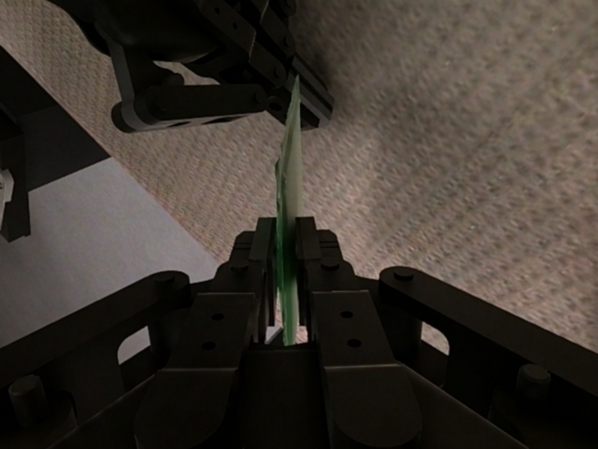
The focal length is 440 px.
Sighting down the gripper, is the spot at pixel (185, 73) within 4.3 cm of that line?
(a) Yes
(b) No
b
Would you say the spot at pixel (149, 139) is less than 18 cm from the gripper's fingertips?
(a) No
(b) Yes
a
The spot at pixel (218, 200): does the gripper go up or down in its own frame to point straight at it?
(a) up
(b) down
b
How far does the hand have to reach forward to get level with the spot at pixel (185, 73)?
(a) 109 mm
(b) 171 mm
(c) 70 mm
b
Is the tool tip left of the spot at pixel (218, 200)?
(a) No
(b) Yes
a
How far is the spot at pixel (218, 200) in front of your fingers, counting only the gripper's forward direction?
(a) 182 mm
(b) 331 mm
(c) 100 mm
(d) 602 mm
a
